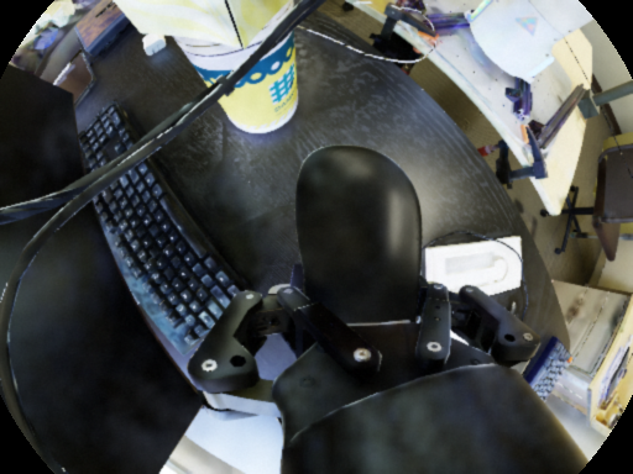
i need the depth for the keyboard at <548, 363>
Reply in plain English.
The camera is 0.339 meters from the keyboard at <548, 363>.
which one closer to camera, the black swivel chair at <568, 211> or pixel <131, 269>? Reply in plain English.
Looks like pixel <131, 269>.
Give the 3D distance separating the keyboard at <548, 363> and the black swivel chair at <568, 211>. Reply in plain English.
Roughly 1.402 meters.
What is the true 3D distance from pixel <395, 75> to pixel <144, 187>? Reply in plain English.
Roughly 0.427 meters.
